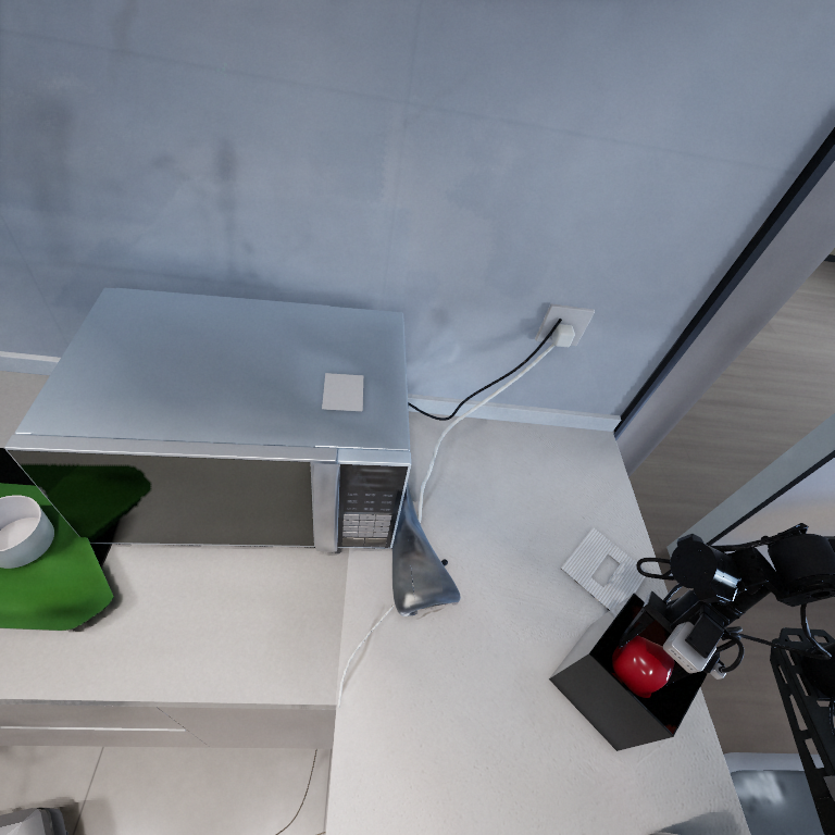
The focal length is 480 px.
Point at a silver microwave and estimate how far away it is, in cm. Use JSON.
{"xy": [265, 416], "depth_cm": 66.9}
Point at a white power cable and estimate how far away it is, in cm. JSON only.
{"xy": [564, 338], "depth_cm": 89.8}
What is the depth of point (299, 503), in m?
0.715
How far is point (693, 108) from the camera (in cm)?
64.5
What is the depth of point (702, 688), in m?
1.632
